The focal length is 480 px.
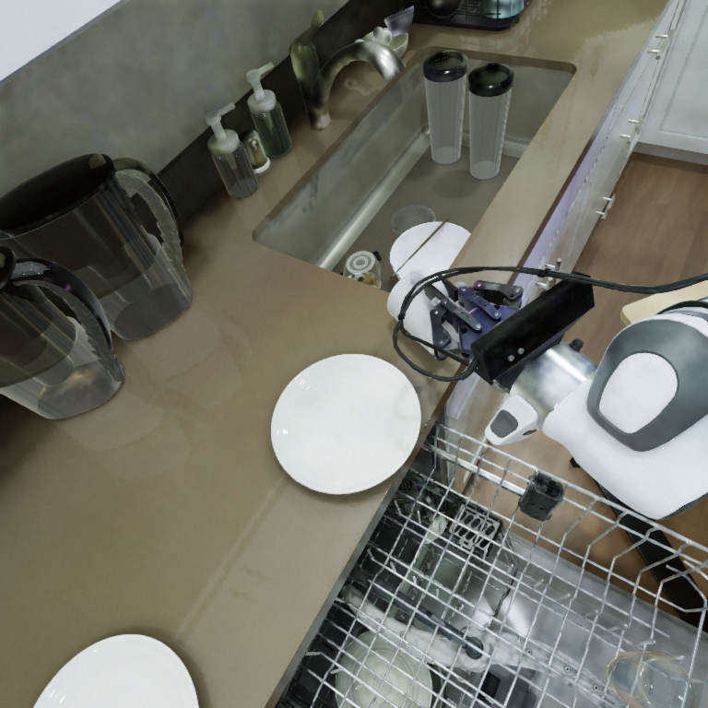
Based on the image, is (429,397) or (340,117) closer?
(429,397)

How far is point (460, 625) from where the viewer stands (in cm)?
115.0

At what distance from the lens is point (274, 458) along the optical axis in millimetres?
657

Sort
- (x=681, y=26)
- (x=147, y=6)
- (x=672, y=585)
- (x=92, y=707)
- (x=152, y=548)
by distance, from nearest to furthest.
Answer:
1. (x=92, y=707)
2. (x=152, y=548)
3. (x=147, y=6)
4. (x=672, y=585)
5. (x=681, y=26)

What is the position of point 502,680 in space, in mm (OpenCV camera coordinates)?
(328, 719, 1063)

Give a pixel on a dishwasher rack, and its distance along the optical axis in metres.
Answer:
(472,652), 0.763 metres

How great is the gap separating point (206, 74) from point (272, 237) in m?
0.312

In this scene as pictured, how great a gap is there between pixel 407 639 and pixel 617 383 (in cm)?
63.3

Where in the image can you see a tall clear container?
(447, 66)

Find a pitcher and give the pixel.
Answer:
[135,265]

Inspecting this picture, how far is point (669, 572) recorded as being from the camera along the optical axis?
121.2cm

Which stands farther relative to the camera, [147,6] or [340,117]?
[340,117]

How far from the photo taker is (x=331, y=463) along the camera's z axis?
62.1cm

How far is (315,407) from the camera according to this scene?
67.0 centimetres

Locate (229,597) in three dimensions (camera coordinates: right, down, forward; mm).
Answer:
(-148, 288, 571)

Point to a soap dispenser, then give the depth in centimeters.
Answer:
(237, 173), 92.7 centimeters

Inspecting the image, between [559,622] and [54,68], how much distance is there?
4.676 feet

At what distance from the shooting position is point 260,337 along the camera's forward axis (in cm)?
77.4

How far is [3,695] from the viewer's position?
554 millimetres

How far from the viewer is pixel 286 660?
1.726 ft

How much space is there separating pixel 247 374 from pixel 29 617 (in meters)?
0.404
